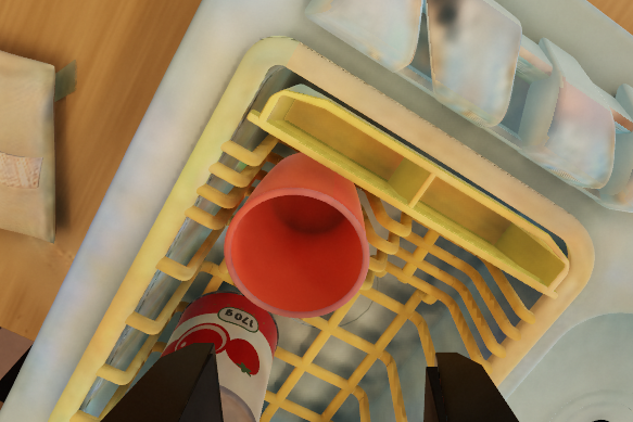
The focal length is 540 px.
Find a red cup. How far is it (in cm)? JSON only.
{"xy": [305, 235], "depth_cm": 20.9}
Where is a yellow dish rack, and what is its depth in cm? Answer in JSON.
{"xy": [338, 139], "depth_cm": 20.2}
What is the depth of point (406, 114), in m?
0.159
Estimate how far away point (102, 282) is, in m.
0.183
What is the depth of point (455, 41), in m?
0.141
